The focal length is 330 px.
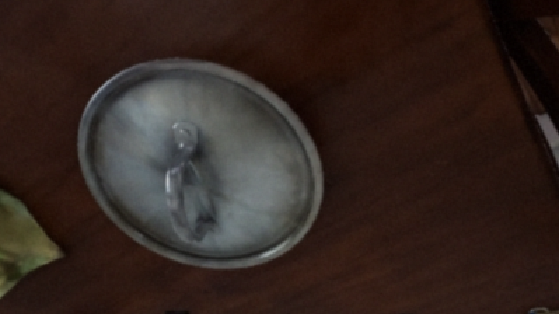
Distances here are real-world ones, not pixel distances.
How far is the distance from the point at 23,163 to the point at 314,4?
0.304m

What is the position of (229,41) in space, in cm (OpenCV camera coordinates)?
(-3.7, -8.7, 24.7)

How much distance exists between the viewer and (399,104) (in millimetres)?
251

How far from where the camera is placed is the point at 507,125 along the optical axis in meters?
0.246

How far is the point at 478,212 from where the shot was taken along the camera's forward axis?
0.288m

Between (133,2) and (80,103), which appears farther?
(80,103)

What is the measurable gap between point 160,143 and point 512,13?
273 millimetres

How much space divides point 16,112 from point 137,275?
201mm

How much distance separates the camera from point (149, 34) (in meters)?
0.253

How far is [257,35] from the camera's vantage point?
0.794 feet

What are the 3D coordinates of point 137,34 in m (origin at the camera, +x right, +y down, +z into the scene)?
(-0.106, -0.093, 0.254)

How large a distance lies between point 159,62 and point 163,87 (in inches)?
0.71

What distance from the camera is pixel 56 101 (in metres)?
0.292

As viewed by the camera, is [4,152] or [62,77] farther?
[4,152]

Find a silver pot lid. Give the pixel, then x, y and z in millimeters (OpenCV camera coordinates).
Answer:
(215,184), at (-49, 21, 258)

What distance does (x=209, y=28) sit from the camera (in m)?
0.245

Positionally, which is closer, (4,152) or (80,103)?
(80,103)

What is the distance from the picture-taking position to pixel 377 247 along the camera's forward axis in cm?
32.2
